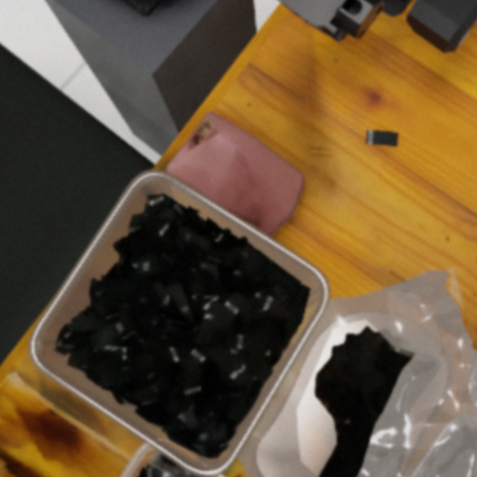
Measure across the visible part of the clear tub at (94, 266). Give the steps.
Actual size: about 16.7 cm
Opposite edges: (116, 422), (247, 221)
Size in the image = sqrt((247 - 116)^2 + (422 - 221)^2) = 240 px
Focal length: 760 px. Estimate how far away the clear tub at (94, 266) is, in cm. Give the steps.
Depth = focal length * actual size / size in the image = 760 * 16.7 / 240 = 52.9 cm
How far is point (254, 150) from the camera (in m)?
0.628
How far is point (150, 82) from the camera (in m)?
0.703
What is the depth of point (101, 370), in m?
0.565
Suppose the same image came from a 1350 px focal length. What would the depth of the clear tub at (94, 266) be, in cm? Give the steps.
Depth = focal length * actual size / size in the image = 1350 * 16.7 / 240 = 93.9 cm
